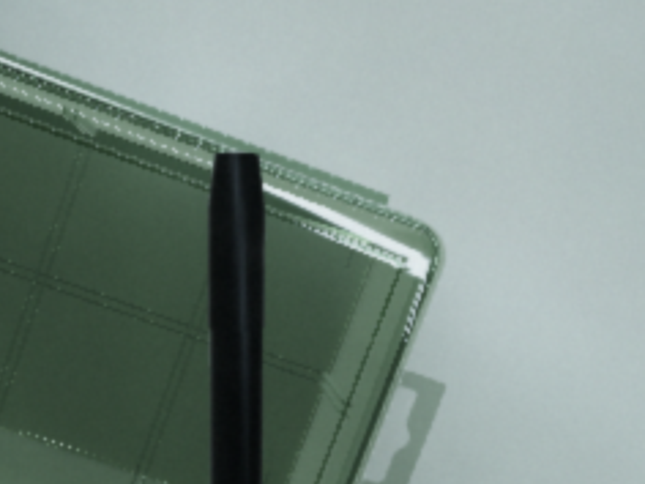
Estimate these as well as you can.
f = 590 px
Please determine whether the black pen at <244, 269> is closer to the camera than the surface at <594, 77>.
Yes.
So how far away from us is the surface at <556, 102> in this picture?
Roughly 21.8cm.
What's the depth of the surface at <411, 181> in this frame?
Roughly 21.2cm.
